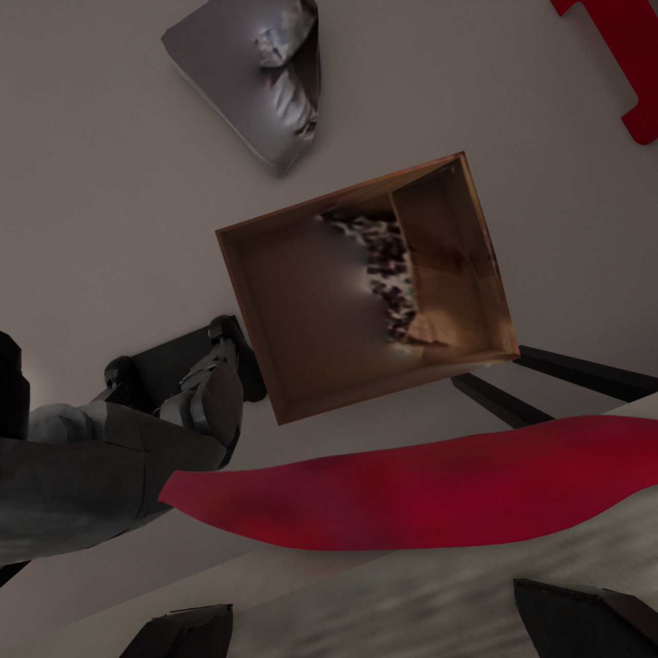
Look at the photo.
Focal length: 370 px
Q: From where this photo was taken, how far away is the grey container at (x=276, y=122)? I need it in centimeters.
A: Around 71.1 cm.
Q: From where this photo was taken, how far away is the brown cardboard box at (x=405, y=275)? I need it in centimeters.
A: Around 63.0 cm.
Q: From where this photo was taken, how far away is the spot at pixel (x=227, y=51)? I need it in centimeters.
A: Around 70.2 cm.
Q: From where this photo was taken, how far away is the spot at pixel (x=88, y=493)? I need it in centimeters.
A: Around 23.0 cm.
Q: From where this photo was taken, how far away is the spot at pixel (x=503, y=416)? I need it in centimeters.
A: Around 58.2 cm.
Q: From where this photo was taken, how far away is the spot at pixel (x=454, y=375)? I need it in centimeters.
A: Around 54.8 cm.
